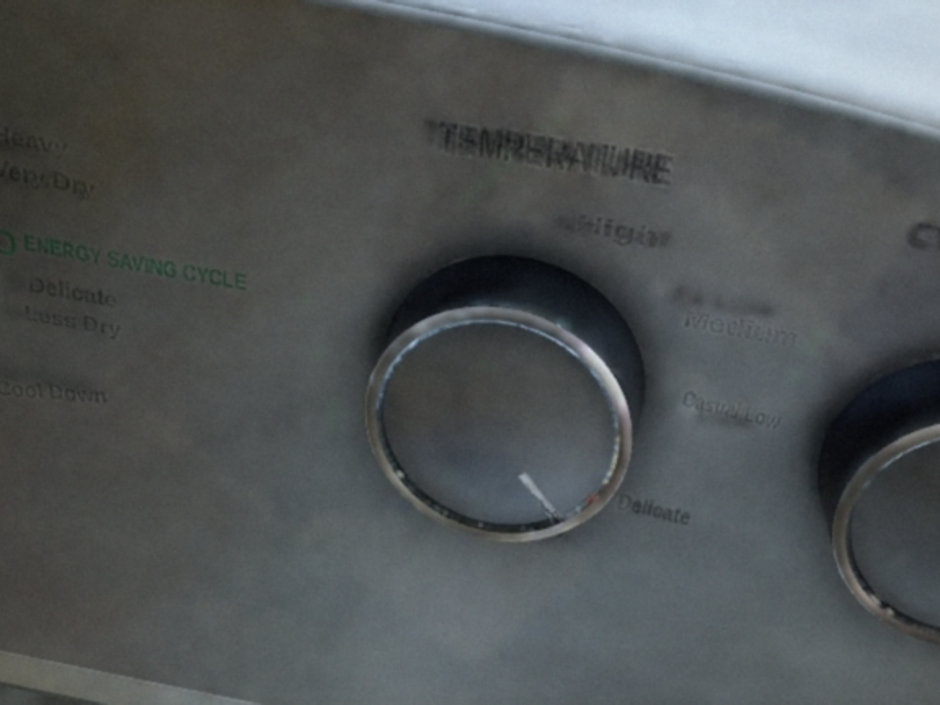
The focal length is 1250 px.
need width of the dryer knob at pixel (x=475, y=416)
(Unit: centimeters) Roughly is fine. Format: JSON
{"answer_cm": 5}
